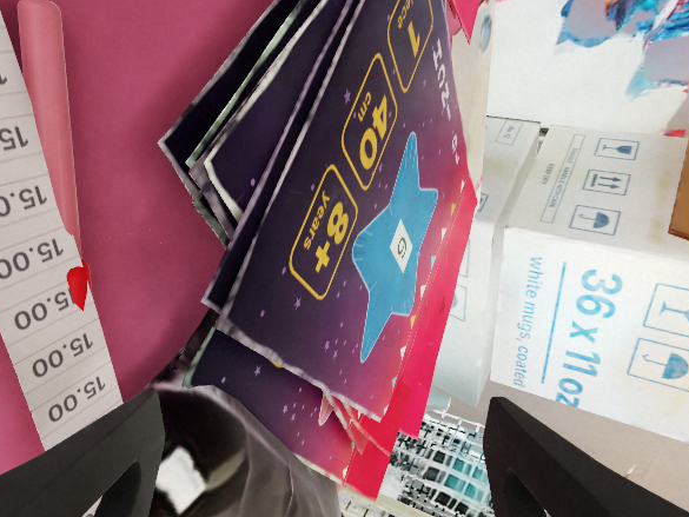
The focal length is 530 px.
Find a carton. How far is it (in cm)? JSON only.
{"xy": [620, 299], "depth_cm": 69.7}
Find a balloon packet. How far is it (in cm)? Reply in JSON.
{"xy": [231, 165], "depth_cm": 14.0}
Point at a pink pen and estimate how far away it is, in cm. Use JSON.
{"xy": [52, 114], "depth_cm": 11.1}
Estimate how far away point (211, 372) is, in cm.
17.3
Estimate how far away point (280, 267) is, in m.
0.162
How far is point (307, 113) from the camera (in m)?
0.162
